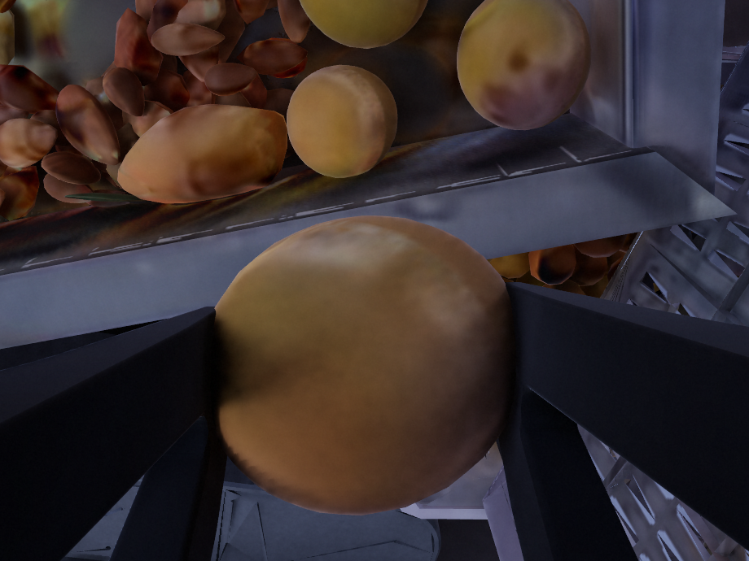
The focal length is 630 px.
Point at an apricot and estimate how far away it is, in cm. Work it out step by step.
Pixel: (253, 156)
Edge pixels: (121, 164), (287, 140)
Span in pixels = √((287 − 121)² + (164 − 140)²) = 168 px
Physical span ≈ 5.4 cm
Depth = focal length × physical span / span in pixels = 630 × 5.4 / 168 = 20.2 cm
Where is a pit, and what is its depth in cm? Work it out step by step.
Pixel: (121, 80)
Edge pixels: (114, 104), (139, 79)
Span in pixels = √((139 − 114)² + (104 − 79)²) = 35 px
Physical span ≈ 1.1 cm
Depth = focal length × physical span / span in pixels = 630 × 1.1 / 35 = 19.8 cm
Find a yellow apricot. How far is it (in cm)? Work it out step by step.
Pixel: (345, 99)
Edge pixels: (341, 65), (341, 177)
Span in pixels = 177 − 65 = 112 px
Physical span ≈ 3.5 cm
Depth = focal length × physical span / span in pixels = 630 × 3.5 / 112 = 19.7 cm
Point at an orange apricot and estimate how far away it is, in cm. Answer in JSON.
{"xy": [358, 408], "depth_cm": 6.0}
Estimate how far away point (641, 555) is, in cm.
30.8
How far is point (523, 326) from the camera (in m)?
0.07
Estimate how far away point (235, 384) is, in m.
0.06
